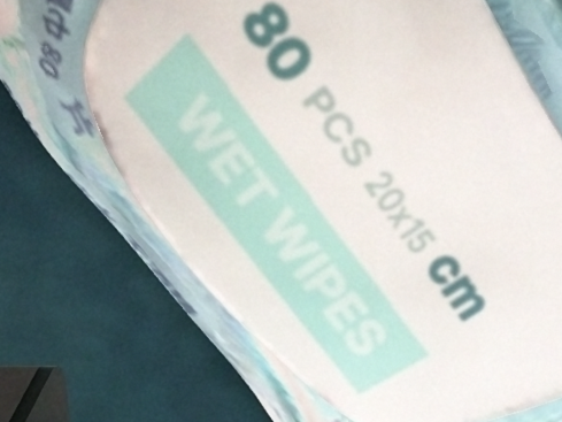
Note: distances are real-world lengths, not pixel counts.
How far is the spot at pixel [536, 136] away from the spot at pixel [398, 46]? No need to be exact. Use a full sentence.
The spot at pixel [398, 46] lies at a distance from the spot at pixel [536, 136] of about 3 centimetres.
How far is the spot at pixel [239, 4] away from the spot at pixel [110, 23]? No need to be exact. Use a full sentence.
The spot at pixel [110, 23] lies at a distance from the spot at pixel [239, 4] of about 2 centimetres.
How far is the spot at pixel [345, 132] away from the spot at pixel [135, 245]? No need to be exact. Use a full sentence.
The spot at pixel [135, 245] lies at a distance from the spot at pixel [345, 132] of about 8 centimetres.
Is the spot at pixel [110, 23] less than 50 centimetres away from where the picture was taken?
yes
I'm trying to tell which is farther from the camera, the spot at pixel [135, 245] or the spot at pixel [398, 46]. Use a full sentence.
Between the spot at pixel [398, 46] and the spot at pixel [135, 245], the one that lies farther from the camera is the spot at pixel [135, 245].
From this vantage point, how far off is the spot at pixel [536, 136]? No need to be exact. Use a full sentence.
The spot at pixel [536, 136] has a depth from the camera of 24 centimetres.
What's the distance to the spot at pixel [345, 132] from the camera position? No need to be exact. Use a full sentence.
Relative to the camera, the spot at pixel [345, 132] sits at a depth of 24 centimetres.
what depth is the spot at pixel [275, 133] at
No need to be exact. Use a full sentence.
In this image, the depth of the spot at pixel [275, 133] is roughly 24 centimetres.
